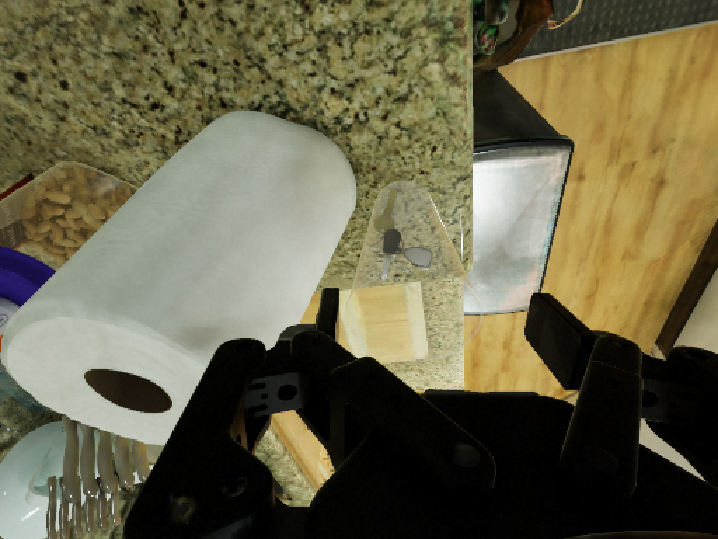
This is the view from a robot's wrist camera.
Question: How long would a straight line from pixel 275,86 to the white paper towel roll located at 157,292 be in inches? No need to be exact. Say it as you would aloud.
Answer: Ten inches

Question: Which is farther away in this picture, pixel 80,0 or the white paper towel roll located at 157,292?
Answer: Pixel 80,0

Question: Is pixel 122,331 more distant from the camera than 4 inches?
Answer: Yes

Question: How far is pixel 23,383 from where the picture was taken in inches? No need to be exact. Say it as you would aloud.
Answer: Eight inches

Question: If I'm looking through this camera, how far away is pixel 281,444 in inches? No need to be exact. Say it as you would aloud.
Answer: Forty-six inches

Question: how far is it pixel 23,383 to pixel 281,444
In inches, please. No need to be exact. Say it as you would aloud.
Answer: Forty-two inches

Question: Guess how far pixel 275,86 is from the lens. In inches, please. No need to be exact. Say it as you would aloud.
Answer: Fourteen inches

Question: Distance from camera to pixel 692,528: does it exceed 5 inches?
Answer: No

